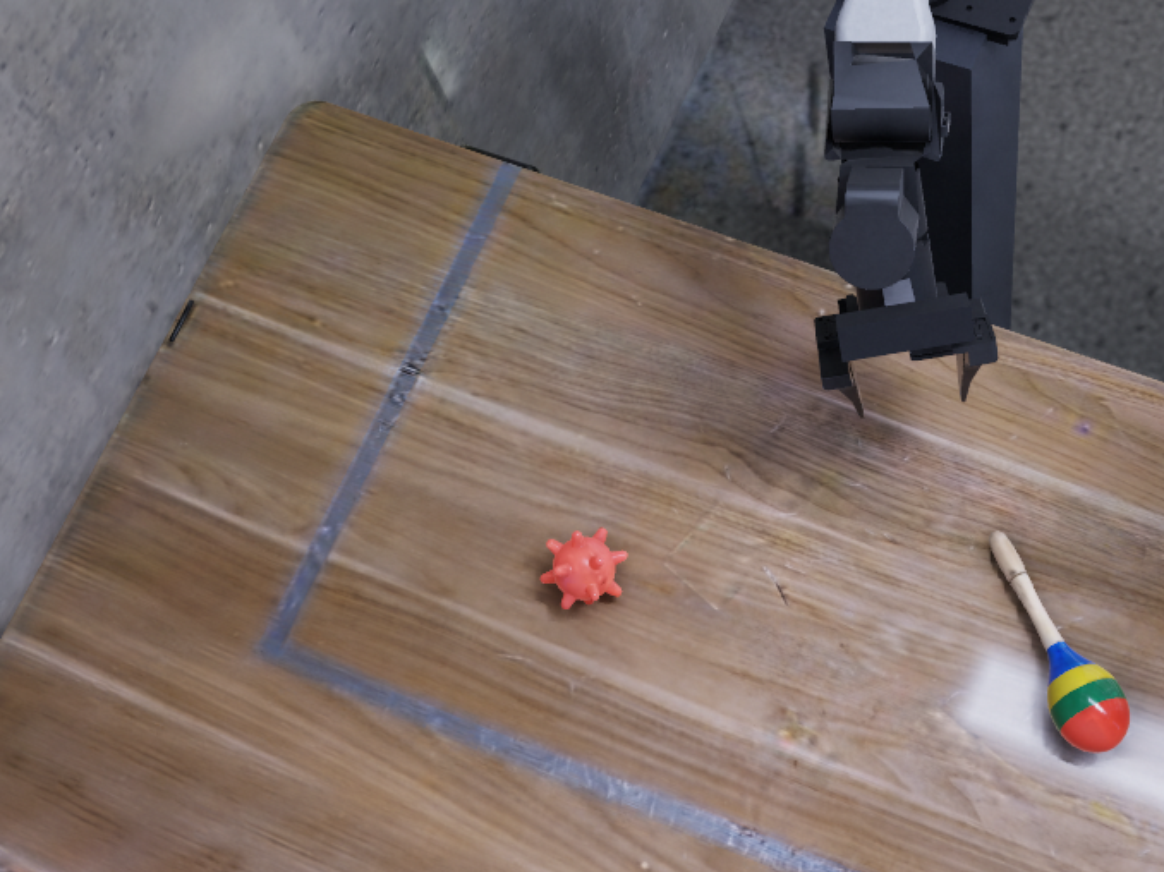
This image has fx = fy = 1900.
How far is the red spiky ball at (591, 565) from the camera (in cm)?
155.1
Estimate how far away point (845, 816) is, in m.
1.47
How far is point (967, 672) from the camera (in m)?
1.49
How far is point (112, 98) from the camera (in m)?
1.52
